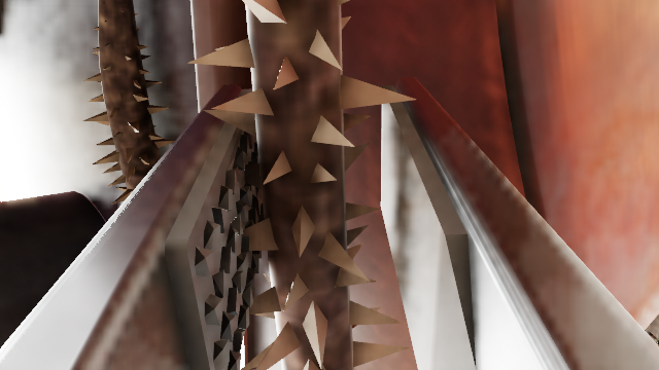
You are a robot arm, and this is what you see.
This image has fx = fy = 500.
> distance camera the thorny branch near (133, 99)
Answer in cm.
17.1 cm.
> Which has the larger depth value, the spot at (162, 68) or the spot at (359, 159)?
The spot at (162, 68).
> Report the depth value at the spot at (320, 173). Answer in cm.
6.3 cm.
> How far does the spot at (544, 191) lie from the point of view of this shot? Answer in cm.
9.3 cm.
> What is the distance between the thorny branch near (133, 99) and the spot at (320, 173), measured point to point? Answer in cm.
13.0 cm.
